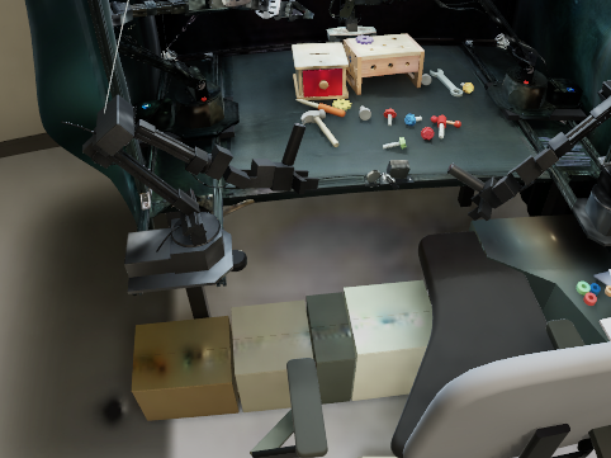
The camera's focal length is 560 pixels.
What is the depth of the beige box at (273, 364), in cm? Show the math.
Real size ≈ 34.2 cm
Edges: (267, 303), (278, 409)
Size in the image = √((278 - 267)² + (409 - 303)²) = 107 px
Depth = focal length × real size / size in the image = 560 × 34.2 / 107 = 179.0 cm
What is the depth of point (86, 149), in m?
0.878
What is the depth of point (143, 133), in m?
0.891
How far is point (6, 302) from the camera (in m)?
2.136
